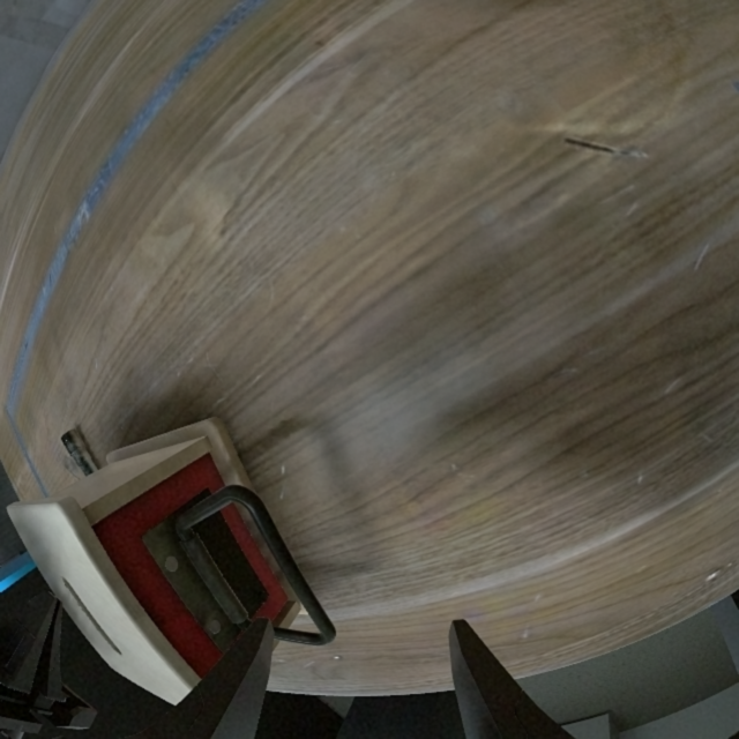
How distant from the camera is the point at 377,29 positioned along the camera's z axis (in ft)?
0.421

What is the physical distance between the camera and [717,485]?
0.125 meters

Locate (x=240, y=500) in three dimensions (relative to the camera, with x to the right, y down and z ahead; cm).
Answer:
(-5.3, 5.4, 14.3)

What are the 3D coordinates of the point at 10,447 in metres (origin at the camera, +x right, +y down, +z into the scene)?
(-0.572, 0.124, 0.392)

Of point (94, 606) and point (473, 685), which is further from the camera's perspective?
point (94, 606)

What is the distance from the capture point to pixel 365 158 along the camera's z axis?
5.81 inches

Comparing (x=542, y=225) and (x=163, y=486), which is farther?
(x=163, y=486)

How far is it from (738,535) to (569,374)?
0.157 metres

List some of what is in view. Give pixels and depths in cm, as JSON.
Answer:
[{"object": "light wooden box", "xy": [114, 628], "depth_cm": 12.4}]

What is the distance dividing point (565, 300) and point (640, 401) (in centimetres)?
5.7

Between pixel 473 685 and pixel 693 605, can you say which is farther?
pixel 693 605

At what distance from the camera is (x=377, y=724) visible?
1.074 feet

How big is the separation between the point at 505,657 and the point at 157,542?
22.6 centimetres

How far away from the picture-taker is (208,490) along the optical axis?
0.190 m

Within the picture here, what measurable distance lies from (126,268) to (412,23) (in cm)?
22.4

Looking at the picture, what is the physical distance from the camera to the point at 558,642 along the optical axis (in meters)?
0.173

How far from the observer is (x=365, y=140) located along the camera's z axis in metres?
0.145

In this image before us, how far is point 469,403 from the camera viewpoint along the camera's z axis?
0.159 meters
